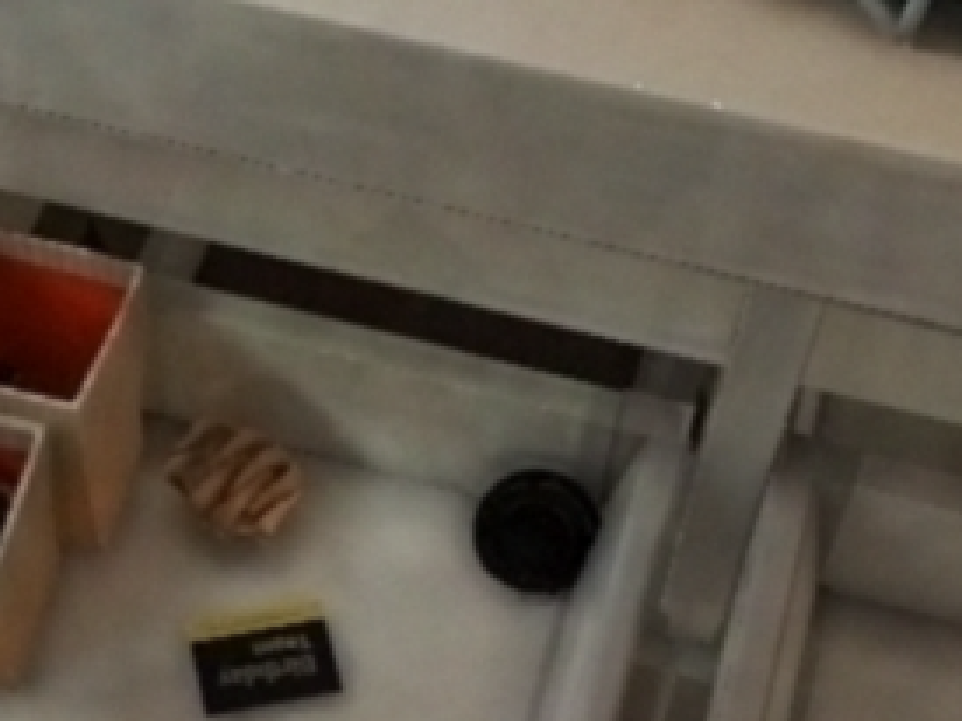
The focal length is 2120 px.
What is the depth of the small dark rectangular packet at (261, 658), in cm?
79.3
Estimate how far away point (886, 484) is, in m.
0.759
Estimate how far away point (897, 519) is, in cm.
76.7
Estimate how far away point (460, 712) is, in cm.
78.6
